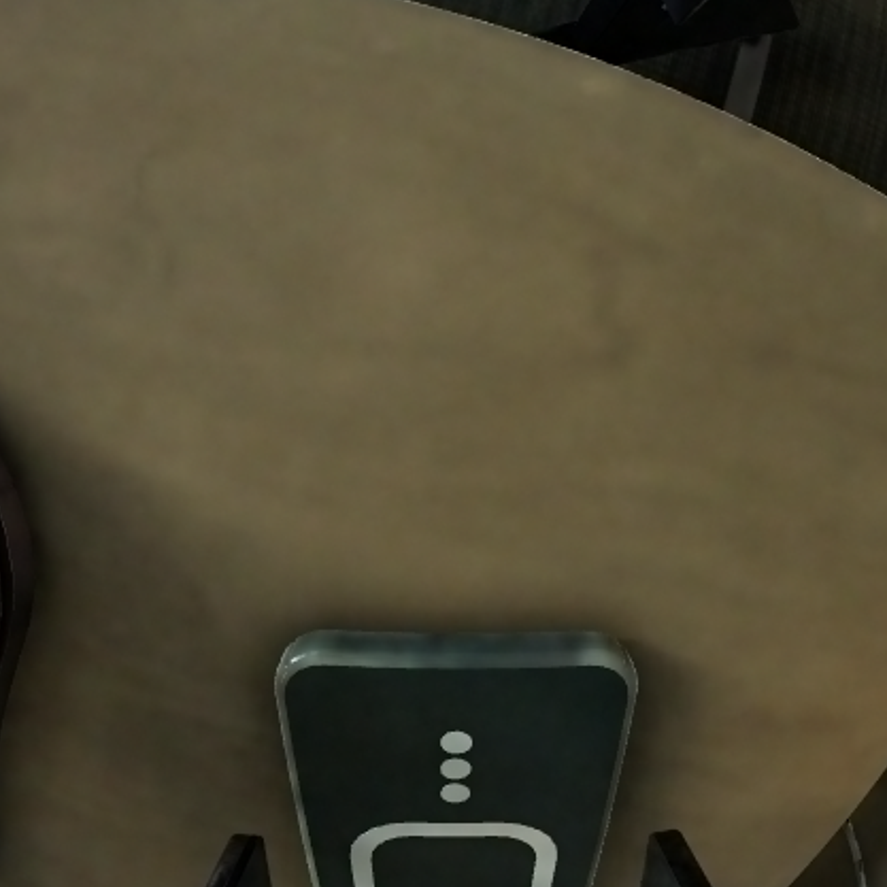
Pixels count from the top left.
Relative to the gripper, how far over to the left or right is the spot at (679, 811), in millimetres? Something like 59 mm to the right.
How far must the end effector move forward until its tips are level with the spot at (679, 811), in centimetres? 0.8 cm more.
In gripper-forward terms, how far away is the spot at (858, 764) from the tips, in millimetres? 8 mm along the approach axis.
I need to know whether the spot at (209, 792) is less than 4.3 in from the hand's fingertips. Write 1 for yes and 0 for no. 1
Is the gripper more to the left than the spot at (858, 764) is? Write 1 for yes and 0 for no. 1
